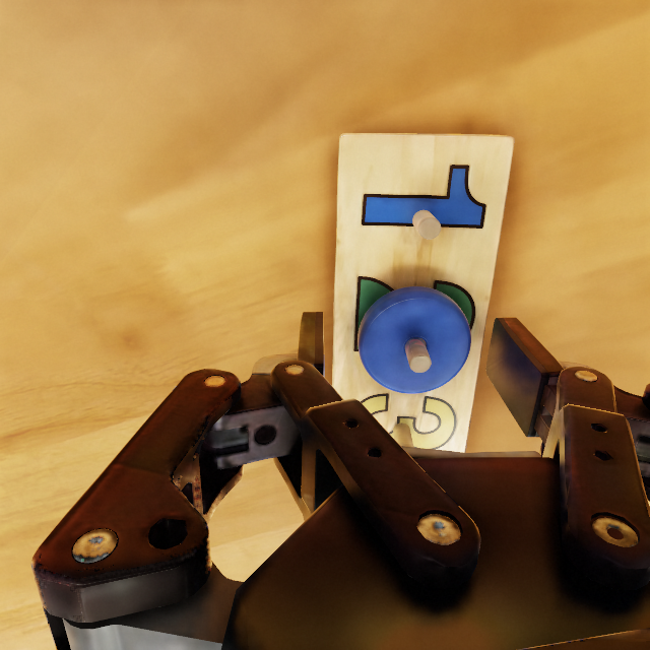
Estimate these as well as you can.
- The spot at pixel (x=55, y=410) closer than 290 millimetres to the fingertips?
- Yep.
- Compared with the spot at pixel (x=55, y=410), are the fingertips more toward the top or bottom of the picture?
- Top.
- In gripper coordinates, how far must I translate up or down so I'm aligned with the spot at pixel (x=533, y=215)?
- Up: 38 millimetres.
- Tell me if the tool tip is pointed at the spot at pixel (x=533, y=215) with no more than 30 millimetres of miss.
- Nope.
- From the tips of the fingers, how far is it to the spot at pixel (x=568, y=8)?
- Around 110 millimetres.
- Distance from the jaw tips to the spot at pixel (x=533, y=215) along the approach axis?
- Around 17 millimetres.
